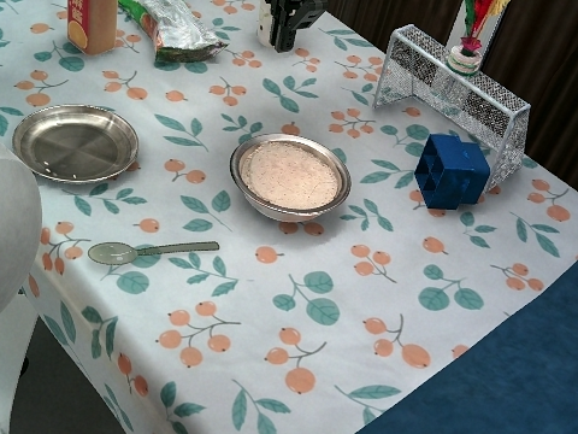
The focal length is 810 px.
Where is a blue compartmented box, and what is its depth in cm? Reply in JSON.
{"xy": [455, 174], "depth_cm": 91.1}
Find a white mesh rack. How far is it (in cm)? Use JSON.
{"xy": [513, 122], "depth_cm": 90.7}
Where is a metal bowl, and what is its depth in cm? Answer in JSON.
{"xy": [320, 151], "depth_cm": 92.8}
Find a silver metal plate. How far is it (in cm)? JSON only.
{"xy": [96, 147], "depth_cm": 91.8}
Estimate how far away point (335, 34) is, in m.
1.200
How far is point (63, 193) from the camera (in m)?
0.858
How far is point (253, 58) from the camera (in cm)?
111.5
